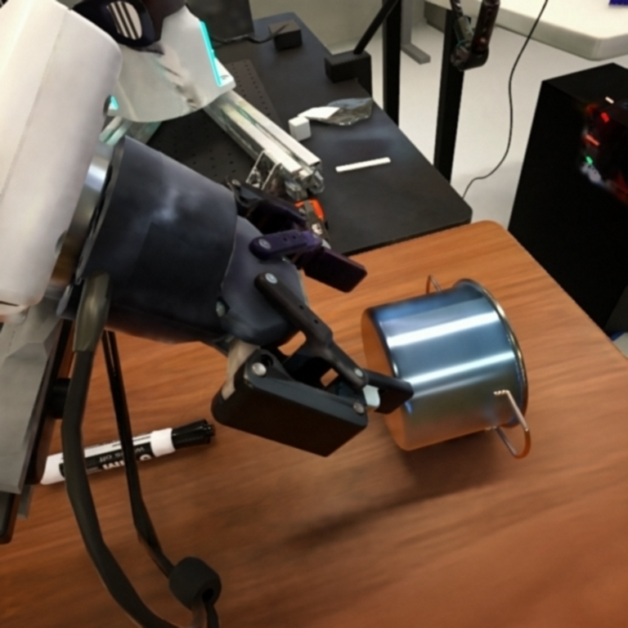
Prompt: Determine the distance from the silver metal container at (409,339) to the white block at (302,131).
Response: 48.9 cm

Prompt: From where this photo was taken, how far away is the bag at (343,117)?
Response: 64.7 cm

Prompt: If I'm looking through this camera, how far away is the spot at pixel (180,289)?
Response: 15.6 cm

